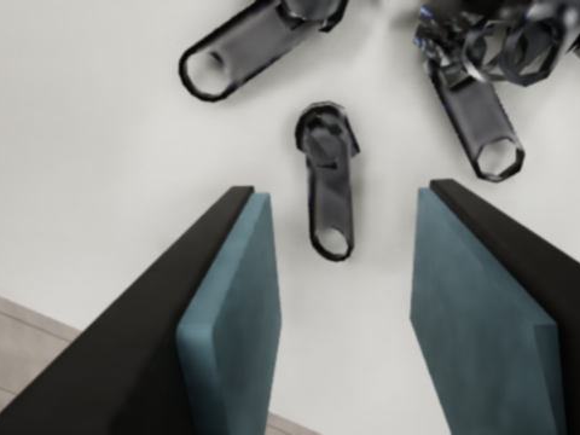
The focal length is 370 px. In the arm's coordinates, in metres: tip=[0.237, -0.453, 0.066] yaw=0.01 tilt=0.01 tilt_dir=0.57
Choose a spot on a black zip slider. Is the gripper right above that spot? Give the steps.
Black zip slider: pixel (230, 41)
Going straight down, the gripper lands at: (339, 226)
Offset right in the picture ≈ -0.020 m
Offset up in the picture ≈ 0.039 m
Picture right, in the arm's axes = (cos(yaw), sin(yaw)) = (cos(0.01), sin(0.01)) = (1.000, 0.010)
Picture up, in the arm's axes = (-sin(yaw), cos(yaw)) = (-0.010, 1.000)
Move = offset right * picture right + offset up * picture up = -0.020 * (1.000, 0.010) + 0.039 * (-0.010, 1.000) = (-0.020, 0.039) m
Target = tip + move = (0.237, -0.453) + (-0.020, 0.039) = (0.217, -0.414) m
Length of the move = sqrt((-0.020)^2 + 0.039^2) = 0.044 m
Lined up (within 0.02 m)? 0.044 >= 0.02, so no
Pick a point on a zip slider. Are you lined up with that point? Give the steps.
Zip slider: pixel (329, 168)
Going straight down, the gripper lands at: (339, 226)
Offset right in the picture ≈ -0.002 m
Offset up in the picture ≈ 0.016 m
Picture right, in the arm's axes = (cos(yaw), sin(yaw)) = (cos(0.01), sin(0.01)) = (1.000, 0.010)
Picture up, in the arm's axes = (-sin(yaw), cos(yaw)) = (-0.010, 1.000)
Move = offset right * picture right + offset up * picture up = -0.002 * (1.000, 0.010) + 0.016 * (-0.010, 1.000) = (-0.002, 0.016) m
Target = tip + move = (0.237, -0.453) + (-0.002, 0.016) = (0.235, -0.437) m
Length of the move = sqrt((-0.002)^2 + 0.016^2) = 0.016 m
Lined up (within 0.02 m)? 0.016 < 0.02, so yes
